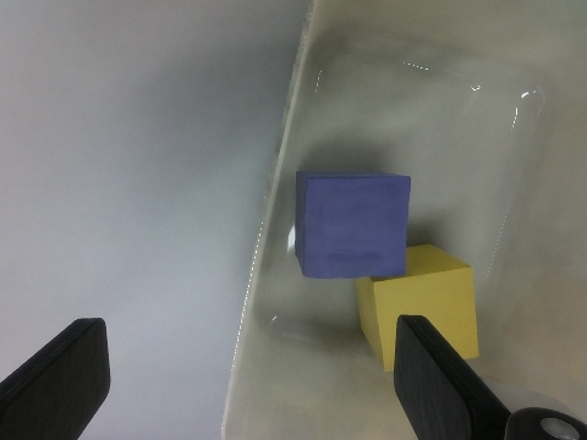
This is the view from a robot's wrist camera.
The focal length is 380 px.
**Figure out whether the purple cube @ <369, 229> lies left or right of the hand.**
Relative to the end effector, the purple cube @ <369, 229> falls on the right.

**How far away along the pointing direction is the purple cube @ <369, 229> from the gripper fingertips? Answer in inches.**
Along the tool axis, the purple cube @ <369, 229> sits beyond the tool tip by 4.6 inches.

